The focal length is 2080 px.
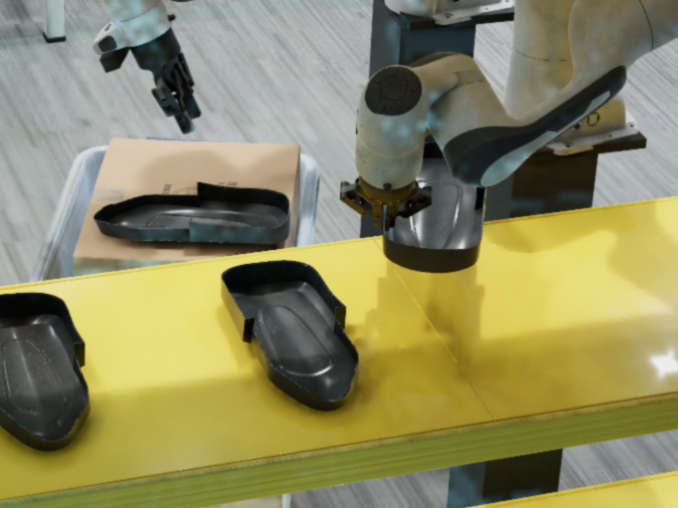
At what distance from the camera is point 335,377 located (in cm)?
273.0

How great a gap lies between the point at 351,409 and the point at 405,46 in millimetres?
1070

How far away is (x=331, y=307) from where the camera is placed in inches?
112.02

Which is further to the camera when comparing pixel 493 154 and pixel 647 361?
pixel 647 361

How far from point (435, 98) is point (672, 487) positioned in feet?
3.70

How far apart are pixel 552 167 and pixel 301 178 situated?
720 millimetres

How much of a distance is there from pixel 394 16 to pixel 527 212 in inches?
22.01

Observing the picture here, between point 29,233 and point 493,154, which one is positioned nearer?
point 493,154

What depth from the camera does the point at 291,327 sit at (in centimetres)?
283.2

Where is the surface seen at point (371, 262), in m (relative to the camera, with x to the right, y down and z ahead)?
(0.047, 0.012, 3.004)

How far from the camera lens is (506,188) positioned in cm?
320.9

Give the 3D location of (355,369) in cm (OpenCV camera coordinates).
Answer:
(2.1, 15.0, 270.6)

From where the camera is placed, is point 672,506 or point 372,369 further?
point 672,506

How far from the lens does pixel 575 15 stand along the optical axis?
2658mm

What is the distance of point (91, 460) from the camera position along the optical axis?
2.56 m

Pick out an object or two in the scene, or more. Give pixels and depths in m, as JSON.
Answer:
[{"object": "black plastic housing", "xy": [23, 338], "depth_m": 2.787}]

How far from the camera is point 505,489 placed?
348.6cm

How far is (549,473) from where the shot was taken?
3502 mm
